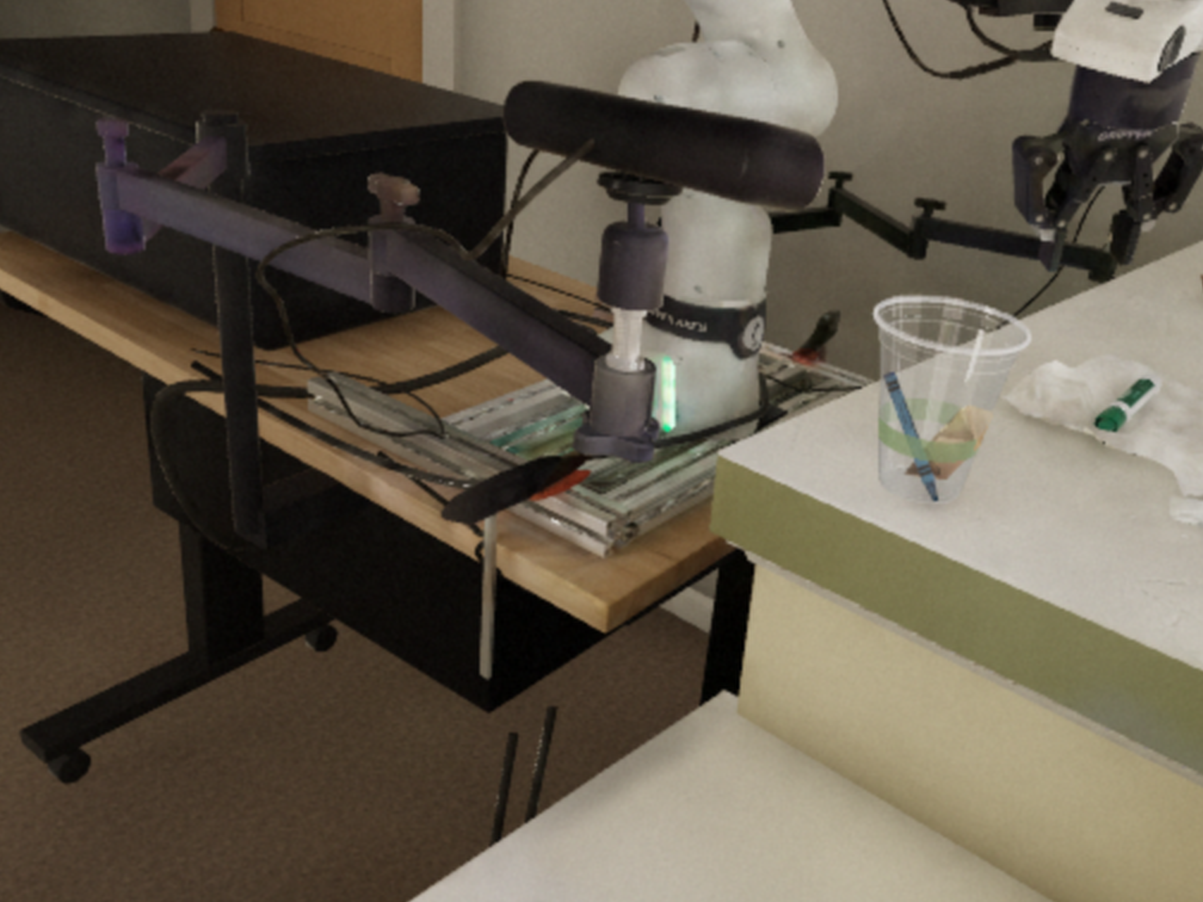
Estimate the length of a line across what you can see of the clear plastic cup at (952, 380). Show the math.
Actual span ≈ 12.8 cm
Edges: (952, 298), (952, 501)
Span in pixels = 501 - 298 = 203 px
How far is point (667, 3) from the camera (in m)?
2.150
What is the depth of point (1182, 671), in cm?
61.3
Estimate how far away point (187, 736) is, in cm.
205.5
